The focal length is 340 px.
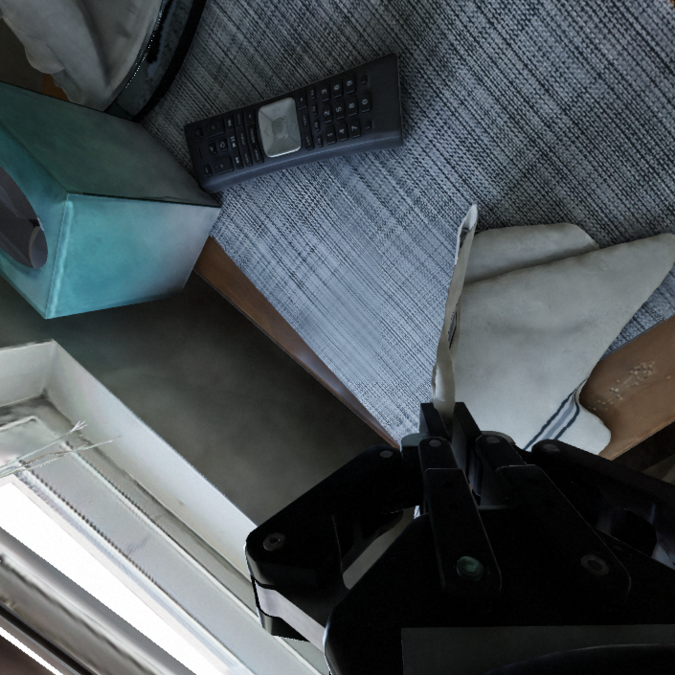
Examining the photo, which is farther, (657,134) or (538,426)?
(538,426)

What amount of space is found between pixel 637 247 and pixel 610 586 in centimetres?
25.2

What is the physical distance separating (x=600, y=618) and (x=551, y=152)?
0.279 m

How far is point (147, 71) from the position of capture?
0.345 meters

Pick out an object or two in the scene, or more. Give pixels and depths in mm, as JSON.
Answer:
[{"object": "teal tissue box", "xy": [120, 236], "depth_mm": 304}, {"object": "white kitchen towel", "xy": [488, 349], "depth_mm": 274}, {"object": "dark grey remote control", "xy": [257, 143], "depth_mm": 309}]

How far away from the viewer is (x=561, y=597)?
0.184ft

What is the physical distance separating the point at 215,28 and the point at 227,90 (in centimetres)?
4.1

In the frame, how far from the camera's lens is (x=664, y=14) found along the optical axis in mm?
209

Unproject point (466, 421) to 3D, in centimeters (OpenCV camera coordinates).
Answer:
(5.5, 3.7, 13.4)

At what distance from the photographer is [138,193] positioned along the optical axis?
0.975 ft

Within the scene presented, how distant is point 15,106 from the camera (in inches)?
11.21

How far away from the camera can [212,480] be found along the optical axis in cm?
30.0

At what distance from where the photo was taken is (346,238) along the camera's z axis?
0.320m

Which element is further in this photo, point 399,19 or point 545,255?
point 399,19

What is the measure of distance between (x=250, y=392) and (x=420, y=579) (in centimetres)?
36.9

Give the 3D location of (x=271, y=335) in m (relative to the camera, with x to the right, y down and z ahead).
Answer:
(-0.064, 0.007, 0.376)

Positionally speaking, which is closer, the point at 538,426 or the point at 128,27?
the point at 538,426

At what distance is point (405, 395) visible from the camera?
321mm
